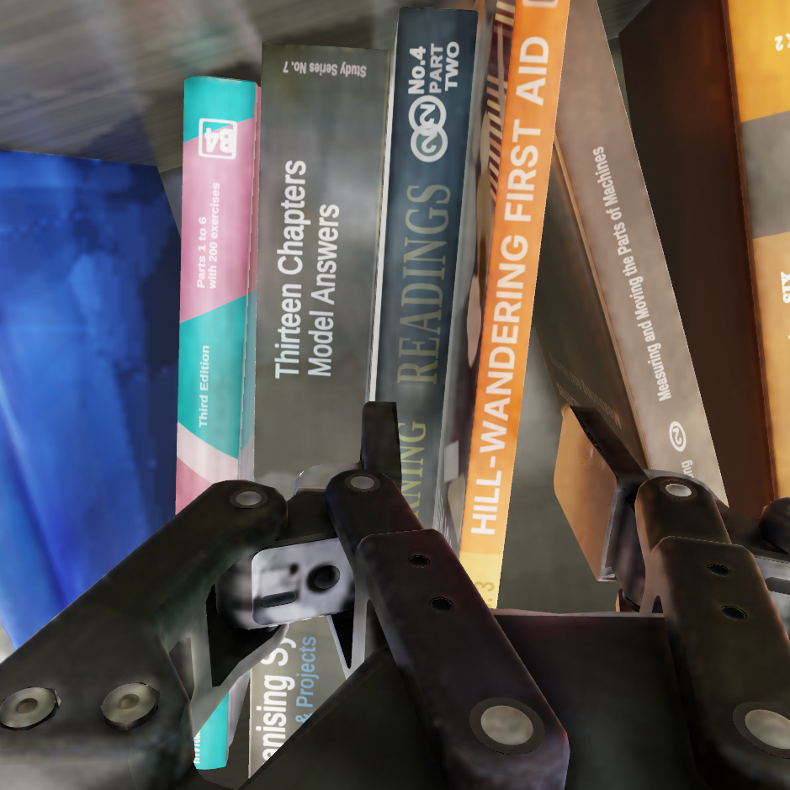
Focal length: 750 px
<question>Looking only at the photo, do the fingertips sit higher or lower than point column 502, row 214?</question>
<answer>In the photo, the fingertips appear lower than point column 502, row 214.</answer>
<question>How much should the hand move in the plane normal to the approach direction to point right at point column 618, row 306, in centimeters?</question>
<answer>Shift 5.6 cm to the right and 1.1 cm up.</answer>
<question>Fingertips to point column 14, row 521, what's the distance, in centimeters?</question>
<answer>Estimated at 11.8 cm.</answer>
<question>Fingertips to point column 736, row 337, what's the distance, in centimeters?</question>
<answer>Estimated at 13.2 cm.</answer>
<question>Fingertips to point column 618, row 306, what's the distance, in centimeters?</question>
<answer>Estimated at 9.7 cm.</answer>
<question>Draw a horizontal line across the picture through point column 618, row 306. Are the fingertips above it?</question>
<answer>No.</answer>
